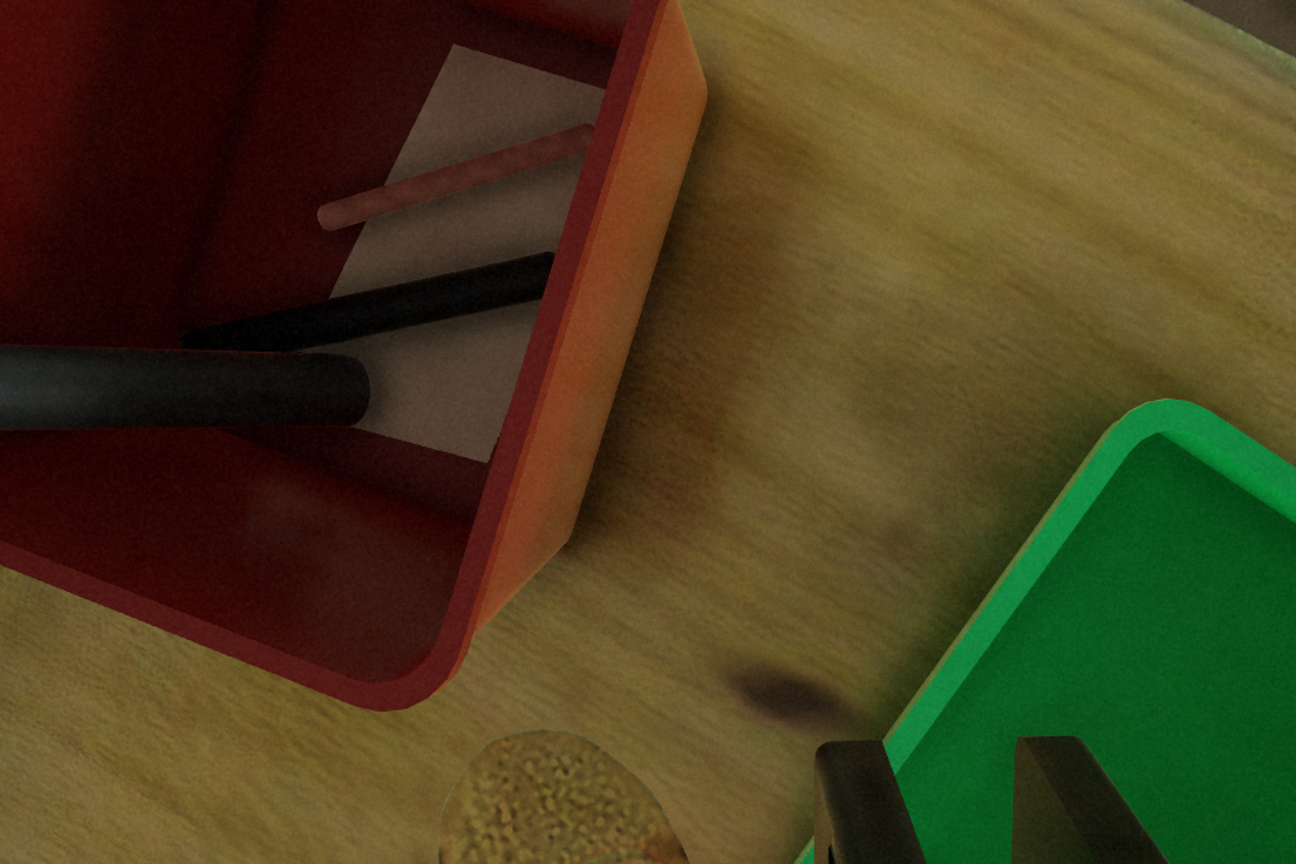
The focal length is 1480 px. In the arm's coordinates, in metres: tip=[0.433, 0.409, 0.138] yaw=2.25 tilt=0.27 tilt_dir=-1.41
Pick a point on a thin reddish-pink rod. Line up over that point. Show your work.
Thin reddish-pink rod: pixel (488, 166)
Going straight down, the gripper lands at: (972, 662)
Gap right in the image ≈ -0.104 m
Gap up in the image ≈ 0.092 m
Image right, in the arm's axes = (cos(yaw), sin(yaw)) = (cos(2.25), sin(2.25)) = (-0.628, 0.778)
Image up, in the arm's axes = (-sin(yaw), cos(yaw)) = (-0.778, -0.628)
Move = gap right × image right + gap up × image up = -0.104 × (-0.628, 0.778) + 0.092 × (-0.778, -0.628) = (-0.006, -0.139) m
Goal = tip + move = (0.433, 0.409) + (-0.006, -0.139) = (0.427, 0.270) m
Length of the move = √((-0.006)² + (-0.139)²) = 0.139 m
Lined up already (within 0.02 m)? 0.139 ≥ 0.02, so no
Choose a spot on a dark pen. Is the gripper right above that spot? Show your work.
Dark pen: pixel (419, 298)
Going straight down, the gripper lands at: (972, 662)
Gap right in the image ≈ -0.118 m
Gap up in the image ≈ 0.064 m
Image right, in the arm's axes = (cos(yaw), sin(yaw)) = (cos(2.25), sin(2.25)) = (-0.628, 0.778)
Image up, in the arm's axes = (-sin(yaw), cos(yaw)) = (-0.778, -0.628)
Move = gap right × image right + gap up × image up = -0.118 × (-0.628, 0.778) + 0.064 × (-0.778, -0.628) = (0.024, -0.132) m
Goal = tip + move = (0.433, 0.409) + (0.024, -0.132) = (0.457, 0.277) m
Length of the move = √(0.024² + (-0.132)²) = 0.134 m
Lined up (within 0.02 m)? 0.134 ≥ 0.02, so no
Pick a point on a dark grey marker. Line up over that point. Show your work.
Dark grey marker: pixel (143, 401)
Going straight down, the gripper lands at: (972, 662)
Gap right in the image ≈ -0.158 m
Gap up in the image ≈ 0.044 m
Image right, in the arm's axes = (cos(yaw), sin(yaw)) = (cos(2.25), sin(2.25)) = (-0.628, 0.778)
Image up, in the arm's axes = (-sin(yaw), cos(yaw)) = (-0.778, -0.628)
Move = gap right × image right + gap up × image up = -0.158 × (-0.628, 0.778) + 0.044 × (-0.778, -0.628) = (0.065, -0.151) m
Goal = tip + move = (0.433, 0.409) + (0.065, -0.151) = (0.498, 0.258) m
Length of the move = √(0.065² + (-0.151)²) = 0.164 m
Lined up already (within 0.02 m)? 0.164 ≥ 0.02, so no
